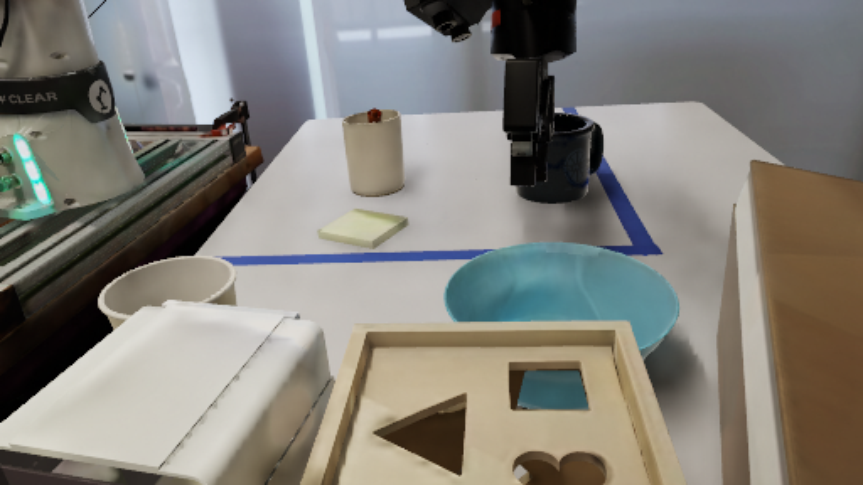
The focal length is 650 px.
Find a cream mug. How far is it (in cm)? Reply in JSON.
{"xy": [369, 157], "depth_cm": 86.5}
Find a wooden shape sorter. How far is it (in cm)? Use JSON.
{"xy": [420, 376], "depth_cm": 31.2}
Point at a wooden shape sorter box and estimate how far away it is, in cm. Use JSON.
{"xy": [643, 394], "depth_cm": 27.5}
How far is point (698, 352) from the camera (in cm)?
53.4
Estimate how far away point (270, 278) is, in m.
0.695
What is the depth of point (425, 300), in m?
0.635
